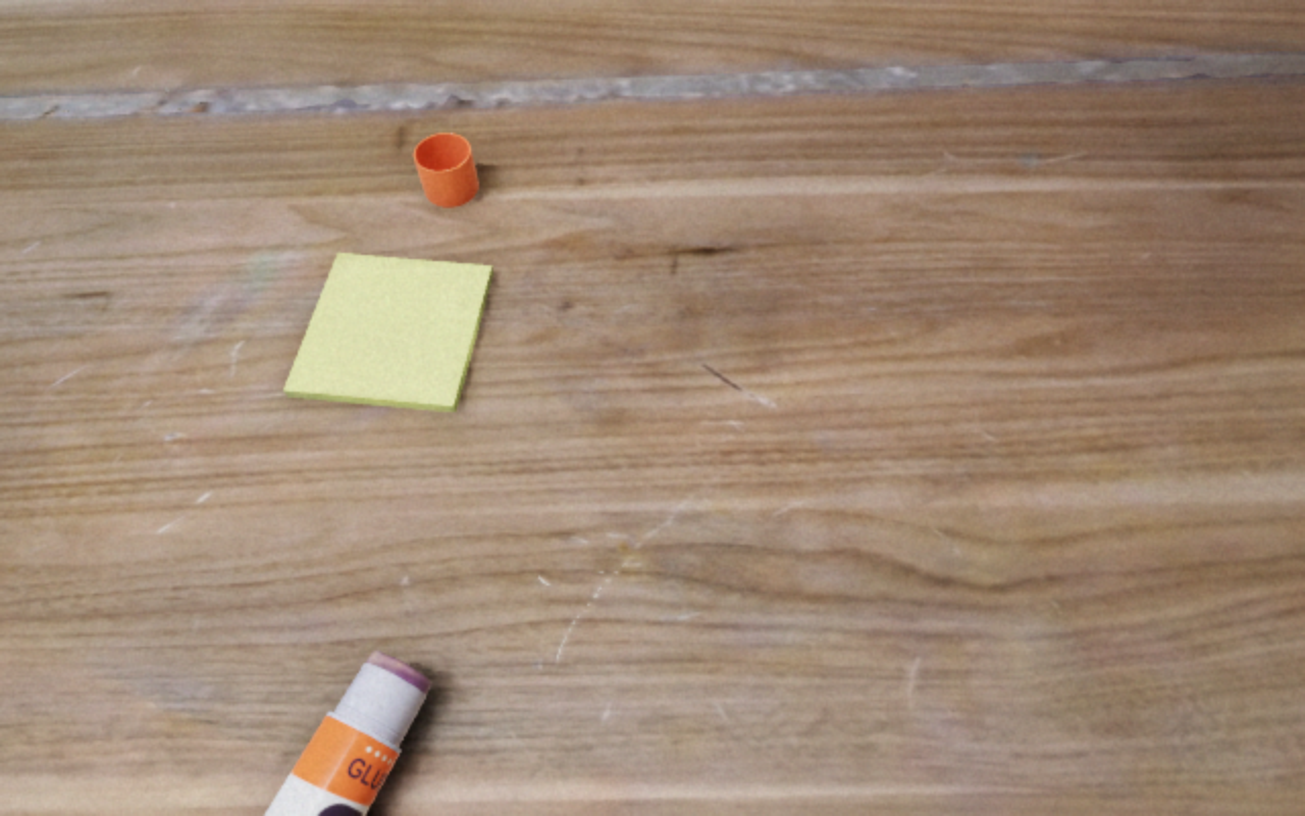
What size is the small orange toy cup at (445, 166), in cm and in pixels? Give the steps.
Real size ≈ 3.6 cm
Edges: (437, 135), (455, 205)
Size in pixels = √((455 − 437)² + (205 − 135)²) = 72 px
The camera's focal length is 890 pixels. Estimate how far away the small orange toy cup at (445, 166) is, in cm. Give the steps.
Depth = focal length × real size ÷ size in pixels = 890 × 3.6 ÷ 72 = 44.5 cm
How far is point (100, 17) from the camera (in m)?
0.53
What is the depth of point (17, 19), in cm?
53.2
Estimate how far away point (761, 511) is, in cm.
35.5
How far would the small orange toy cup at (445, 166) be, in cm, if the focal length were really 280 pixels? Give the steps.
Depth = focal length × real size ÷ size in pixels = 280 × 3.6 ÷ 72 = 14.0 cm
